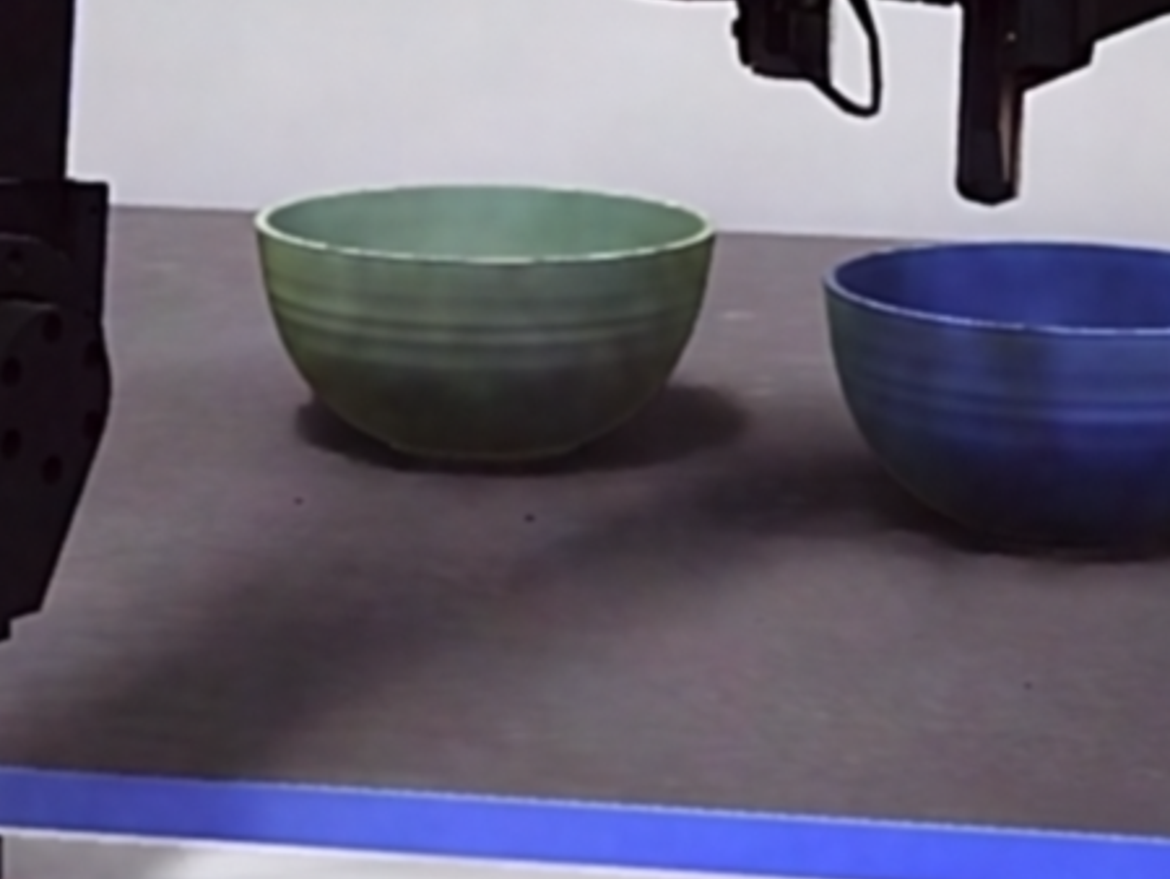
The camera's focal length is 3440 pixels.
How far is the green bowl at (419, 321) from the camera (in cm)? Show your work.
Real size ≈ 13.1 cm
Opposite edges: (275, 323), (694, 323)
Size in the image = 694 - 275 = 419 px
Depth = focal length · real size / size in the image = 3440 · 13.1 / 419 = 107.6 cm
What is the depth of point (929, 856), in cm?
76.0
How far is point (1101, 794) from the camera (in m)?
0.783
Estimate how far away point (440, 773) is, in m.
0.786
